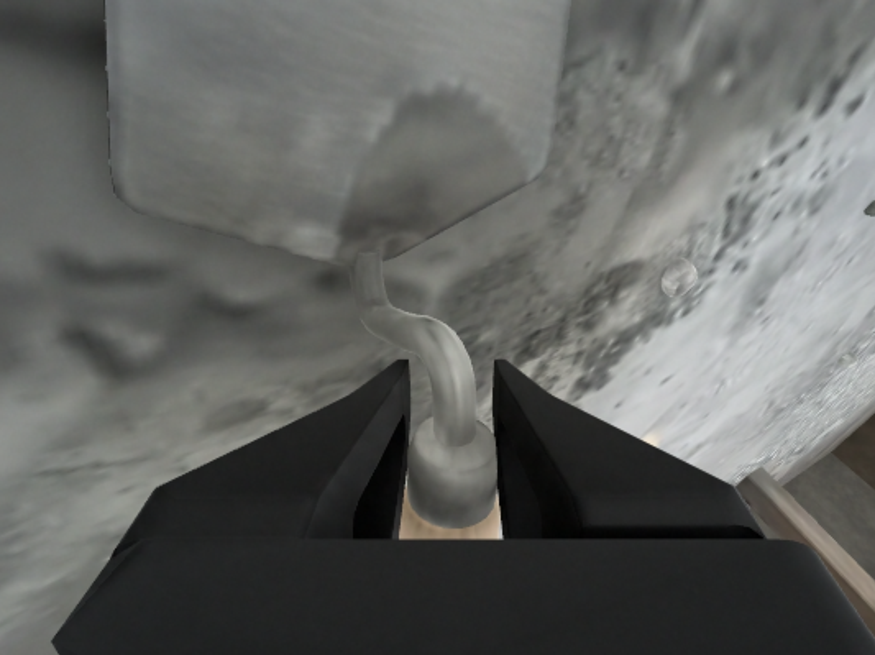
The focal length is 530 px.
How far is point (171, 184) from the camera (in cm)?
11.3
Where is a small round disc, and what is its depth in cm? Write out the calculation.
Pixel: (677, 284)
Edge pixels: (664, 292), (692, 264)
Size in the image = √((692 − 664)² + (292 − 264)²) = 40 px
Actual size ≈ 2.0 cm
Depth = focal length × actual size / size in the image = 530 × 2.0 / 40 = 26.5 cm
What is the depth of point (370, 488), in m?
0.111
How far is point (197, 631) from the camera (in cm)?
4.6
